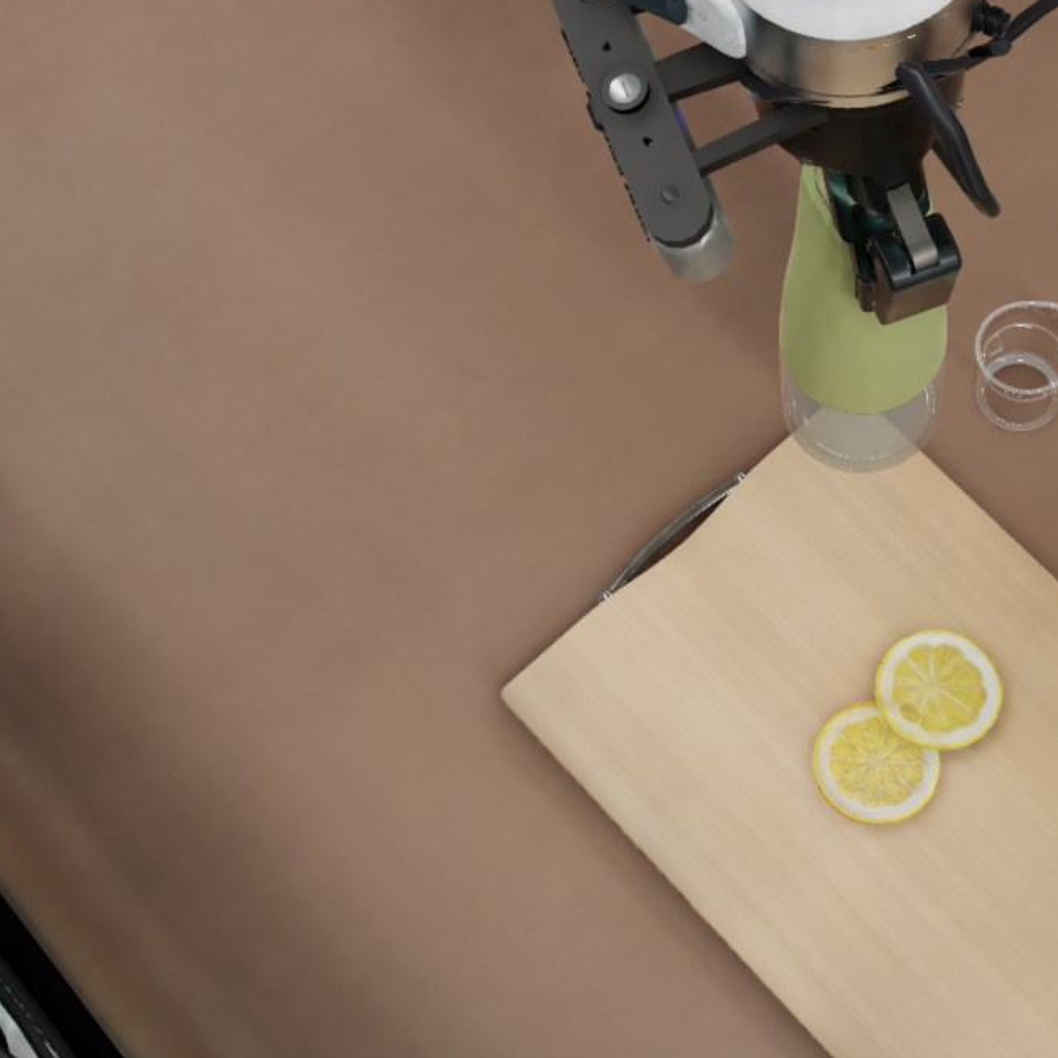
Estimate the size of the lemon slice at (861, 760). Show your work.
Physical size ≈ 6.0 cm
Endpoints: (822, 729), (921, 808)
Size in pixels = √((921 − 822)² + (808 − 729)²) = 127 px
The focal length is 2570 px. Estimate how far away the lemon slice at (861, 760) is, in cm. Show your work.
Distance from the camera = focal length × physical size / size in pixels = 2570 × 6.0 / 127 = 121.4 cm
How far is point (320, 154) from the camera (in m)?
1.409
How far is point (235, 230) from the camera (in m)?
1.400
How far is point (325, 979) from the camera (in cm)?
125.0
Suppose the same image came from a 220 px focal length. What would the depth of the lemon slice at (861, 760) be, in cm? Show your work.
Distance from the camera = focal length × physical size / size in pixels = 220 × 6.0 / 127 = 10.4 cm
